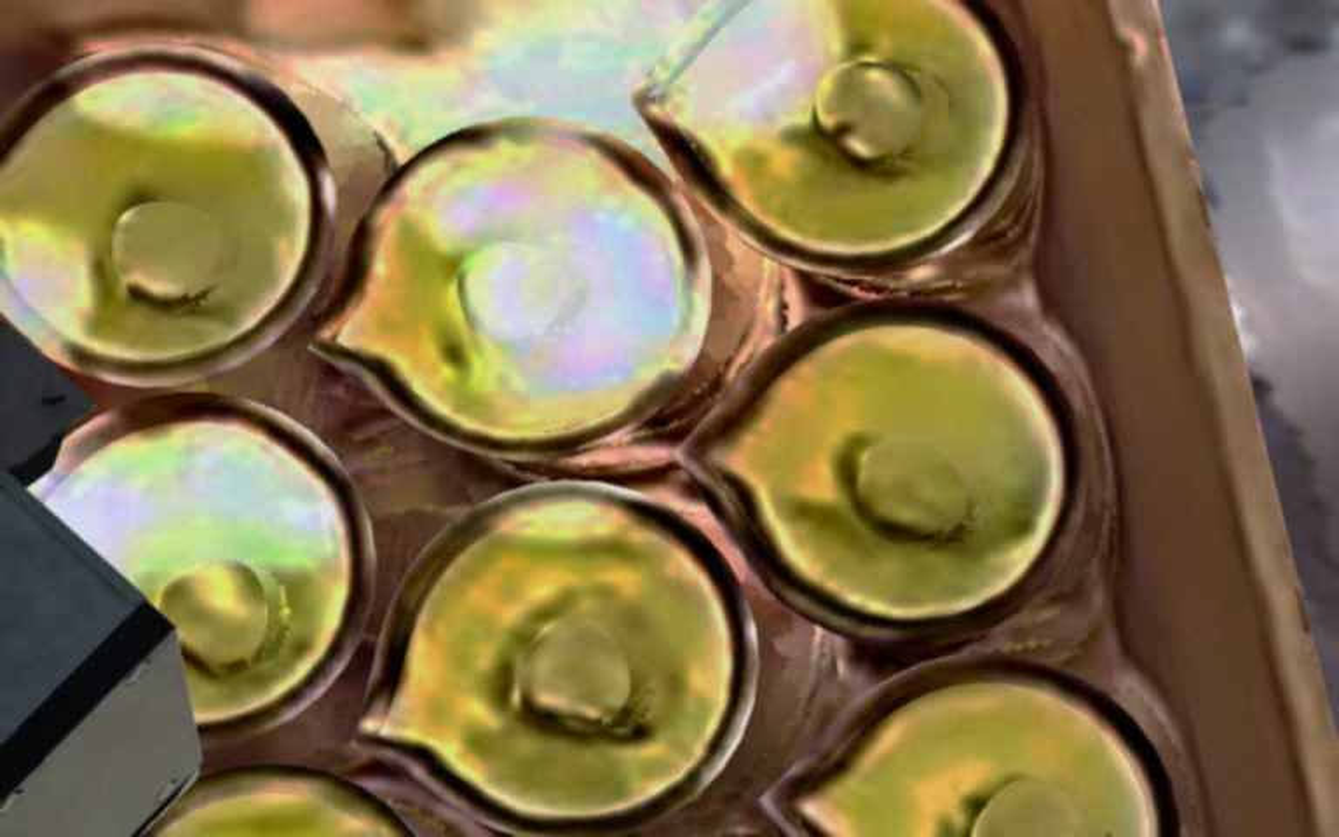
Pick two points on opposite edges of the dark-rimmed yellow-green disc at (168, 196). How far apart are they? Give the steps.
True size ~ 6.9 cm
Edges: (168, 44), (168, 386)
Size in pixels = 386 - 44 = 342 px
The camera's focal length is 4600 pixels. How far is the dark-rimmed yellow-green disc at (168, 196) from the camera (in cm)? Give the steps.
Depth = focal length * true size / size in pixels = 4600 * 6.9 / 342 = 92.8 cm
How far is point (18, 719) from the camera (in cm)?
66.5
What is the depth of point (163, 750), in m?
0.72
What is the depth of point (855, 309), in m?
0.88
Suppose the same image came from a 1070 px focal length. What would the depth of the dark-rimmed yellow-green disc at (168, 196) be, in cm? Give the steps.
Depth = focal length * true size / size in pixels = 1070 * 6.9 / 342 = 21.6 cm
